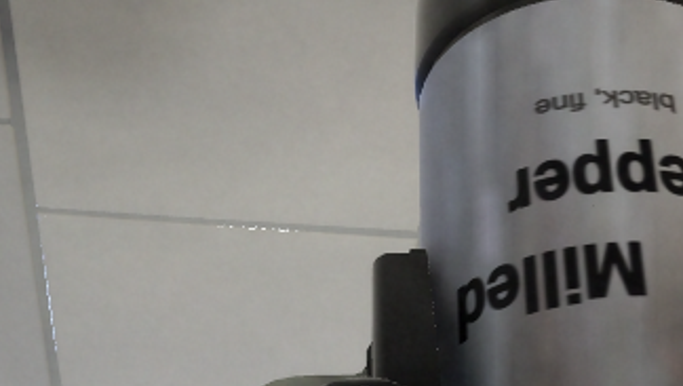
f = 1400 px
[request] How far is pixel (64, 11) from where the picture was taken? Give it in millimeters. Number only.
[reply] 324
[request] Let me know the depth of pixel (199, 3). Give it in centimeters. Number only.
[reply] 32.1
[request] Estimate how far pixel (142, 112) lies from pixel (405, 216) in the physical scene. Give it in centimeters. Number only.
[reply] 8.2
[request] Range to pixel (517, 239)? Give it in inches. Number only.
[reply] 5.9
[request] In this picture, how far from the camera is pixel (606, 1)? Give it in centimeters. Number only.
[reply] 16.3
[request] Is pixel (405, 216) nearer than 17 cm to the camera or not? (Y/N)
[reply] N
